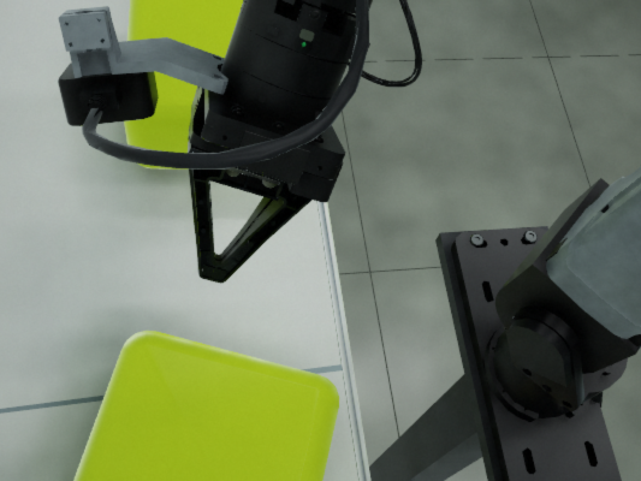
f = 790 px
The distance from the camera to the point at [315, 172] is 0.355 m.
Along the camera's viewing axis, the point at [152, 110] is 0.377 m out.
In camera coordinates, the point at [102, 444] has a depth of 0.404 m.
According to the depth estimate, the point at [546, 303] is 0.384 m from the camera.
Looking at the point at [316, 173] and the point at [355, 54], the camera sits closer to the point at [355, 54].
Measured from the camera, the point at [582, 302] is 0.363 m away.
